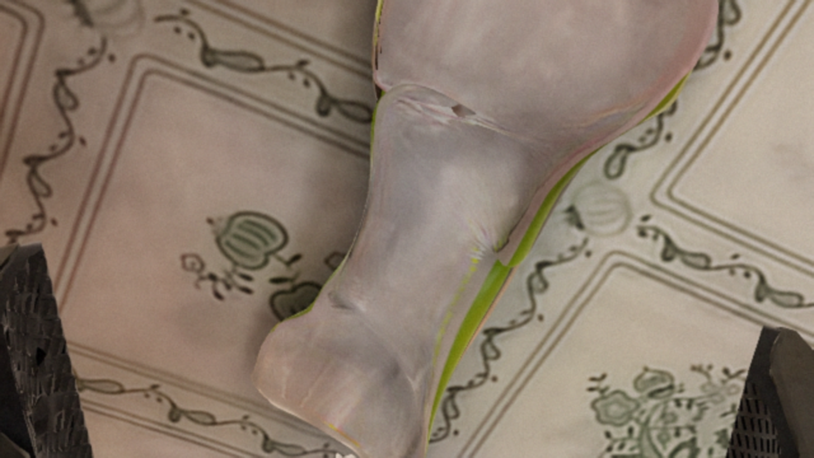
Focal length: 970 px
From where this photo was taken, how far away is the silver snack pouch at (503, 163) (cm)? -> By my estimate, the silver snack pouch at (503, 163) is 16.3 cm from the camera.
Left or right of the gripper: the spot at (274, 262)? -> Horizontally, the spot at (274, 262) is offset from the gripper to the left.
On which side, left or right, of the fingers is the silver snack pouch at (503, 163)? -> The side of the gripper that the silver snack pouch at (503, 163) is on is the right.
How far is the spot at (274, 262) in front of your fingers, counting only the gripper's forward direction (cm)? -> The along-axis distance from the fingertips to the spot at (274, 262) works out to 4.8 cm.
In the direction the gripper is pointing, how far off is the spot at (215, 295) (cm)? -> The forward distance from the fingertips along the gripper's axis to the spot at (215, 295) is 4.8 cm.
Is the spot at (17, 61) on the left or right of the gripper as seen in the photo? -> Horizontally, the spot at (17, 61) is offset from the gripper to the left.
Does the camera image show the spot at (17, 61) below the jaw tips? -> No.
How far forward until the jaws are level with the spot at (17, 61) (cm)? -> The forward offset of the spot at (17, 61) from the gripper's fingertips along the gripper's pointing direction is 4.6 cm.
